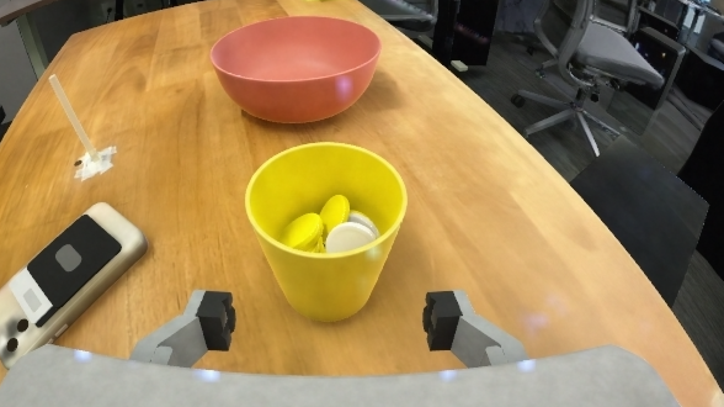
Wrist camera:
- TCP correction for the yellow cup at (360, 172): Right by 1.7 centimetres, up by 2.3 centimetres.
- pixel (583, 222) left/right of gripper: Right.
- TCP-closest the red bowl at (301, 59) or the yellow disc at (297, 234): The yellow disc.
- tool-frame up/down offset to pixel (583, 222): Down by 3.5 centimetres.
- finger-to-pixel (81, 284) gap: 18.2 centimetres.
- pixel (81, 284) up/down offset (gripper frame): Down by 4.6 centimetres.
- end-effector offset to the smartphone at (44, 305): Left by 19.4 centimetres, down by 5.4 centimetres, forward by 3.9 centimetres.
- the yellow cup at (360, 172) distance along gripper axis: 8.3 centimetres.
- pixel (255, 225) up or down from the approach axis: Up.
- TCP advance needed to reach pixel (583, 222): 12.4 centimetres.
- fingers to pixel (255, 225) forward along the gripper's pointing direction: 3.1 centimetres.
